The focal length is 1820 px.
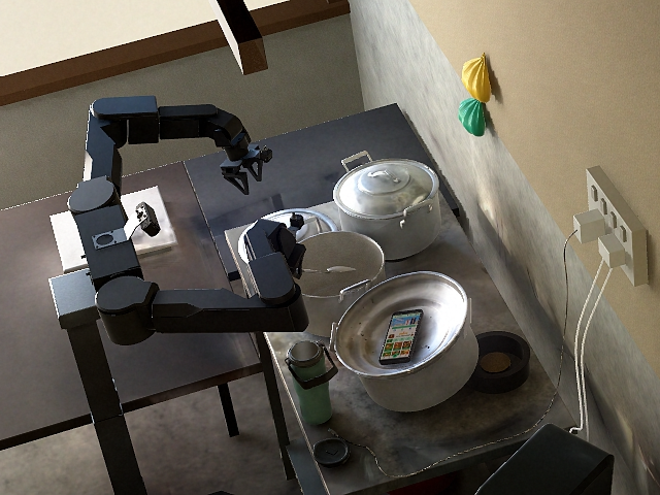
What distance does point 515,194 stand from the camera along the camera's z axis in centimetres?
454.7

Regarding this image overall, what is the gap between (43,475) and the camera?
18.492 feet

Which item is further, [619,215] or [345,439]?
[345,439]

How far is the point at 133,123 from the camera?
15.099 feet

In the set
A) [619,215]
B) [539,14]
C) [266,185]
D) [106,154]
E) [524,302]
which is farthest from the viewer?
[266,185]

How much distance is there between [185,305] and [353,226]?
30.96 inches

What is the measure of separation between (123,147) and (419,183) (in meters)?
1.779

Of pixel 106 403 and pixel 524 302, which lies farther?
pixel 524 302

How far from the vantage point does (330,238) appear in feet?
15.243

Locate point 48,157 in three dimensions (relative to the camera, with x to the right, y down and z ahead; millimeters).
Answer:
(-942, -302, 6096)

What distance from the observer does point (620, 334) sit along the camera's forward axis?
396.9 centimetres

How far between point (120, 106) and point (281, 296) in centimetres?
96.2

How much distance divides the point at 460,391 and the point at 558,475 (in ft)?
1.944

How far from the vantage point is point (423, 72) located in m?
5.211

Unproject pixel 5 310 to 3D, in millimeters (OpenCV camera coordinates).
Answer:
(-910, 178, 5104)

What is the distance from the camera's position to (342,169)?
17.746 ft

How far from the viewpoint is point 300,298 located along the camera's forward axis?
3.907 metres
